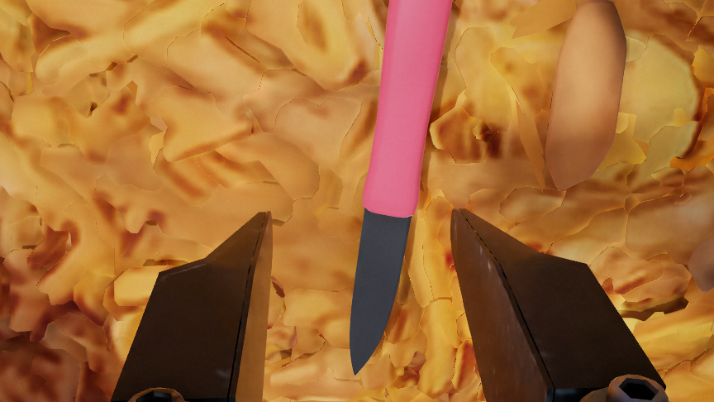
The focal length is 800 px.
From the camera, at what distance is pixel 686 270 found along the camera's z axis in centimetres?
25.6

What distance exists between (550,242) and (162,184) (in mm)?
140

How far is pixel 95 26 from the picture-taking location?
25.4 cm

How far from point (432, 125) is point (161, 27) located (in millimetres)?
91

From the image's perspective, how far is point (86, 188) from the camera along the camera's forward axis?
0.992 ft

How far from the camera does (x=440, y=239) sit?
27.0cm

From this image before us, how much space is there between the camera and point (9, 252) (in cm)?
34.1

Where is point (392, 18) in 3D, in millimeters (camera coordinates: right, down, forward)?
(10, -54, 235)

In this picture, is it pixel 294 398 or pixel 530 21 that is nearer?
pixel 530 21

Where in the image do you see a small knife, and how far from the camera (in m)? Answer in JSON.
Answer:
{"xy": [390, 165], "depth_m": 0.250}

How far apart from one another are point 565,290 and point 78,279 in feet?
0.902

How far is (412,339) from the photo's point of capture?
0.299m

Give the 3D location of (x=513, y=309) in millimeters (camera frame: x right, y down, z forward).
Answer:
(18, 13, 92)

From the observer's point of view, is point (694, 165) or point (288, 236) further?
point (288, 236)

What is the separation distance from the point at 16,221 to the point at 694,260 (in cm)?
26.0

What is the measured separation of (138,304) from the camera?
30.8 cm

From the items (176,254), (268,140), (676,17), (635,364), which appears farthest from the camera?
(176,254)

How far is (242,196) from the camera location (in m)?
0.286
